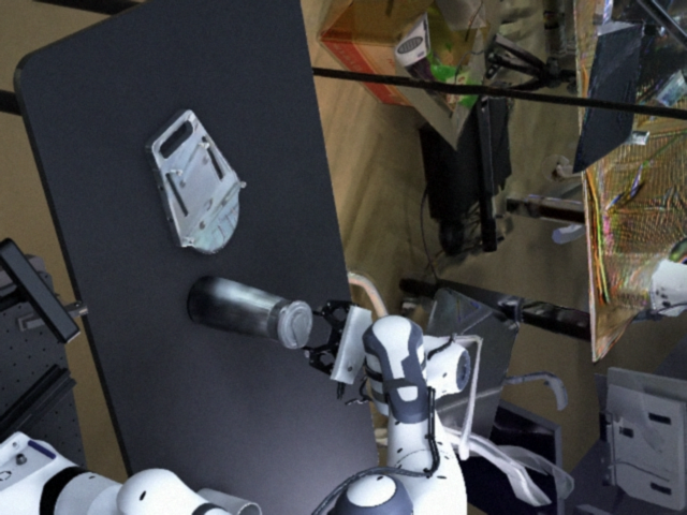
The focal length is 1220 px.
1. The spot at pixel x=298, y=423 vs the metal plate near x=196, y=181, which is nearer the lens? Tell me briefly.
The metal plate near x=196, y=181, it seems.
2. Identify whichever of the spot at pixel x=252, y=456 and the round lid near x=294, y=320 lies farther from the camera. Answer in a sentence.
I'd go with the spot at pixel x=252, y=456.
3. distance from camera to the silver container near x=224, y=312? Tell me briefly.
About 2.24 m from the camera.
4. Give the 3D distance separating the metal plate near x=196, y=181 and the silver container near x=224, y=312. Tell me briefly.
~0.25 m
